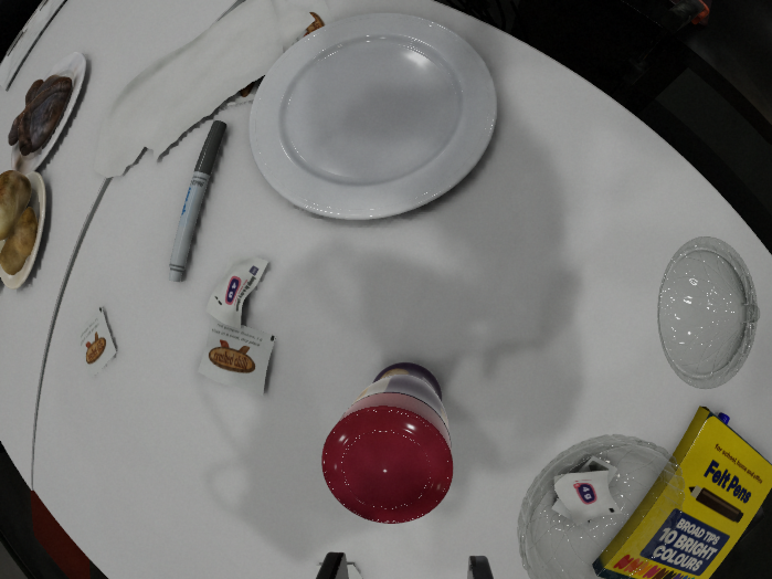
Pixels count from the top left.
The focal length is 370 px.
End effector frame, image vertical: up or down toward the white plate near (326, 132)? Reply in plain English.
Up, toward the white plate near (326, 132).
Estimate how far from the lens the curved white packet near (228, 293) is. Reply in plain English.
The camera is 23.4 cm from the curved white packet near (228, 293).
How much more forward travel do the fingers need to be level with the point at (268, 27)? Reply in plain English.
10.8 cm along the approach axis.
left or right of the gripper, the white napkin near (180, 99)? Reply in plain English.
Left, judging by the image.
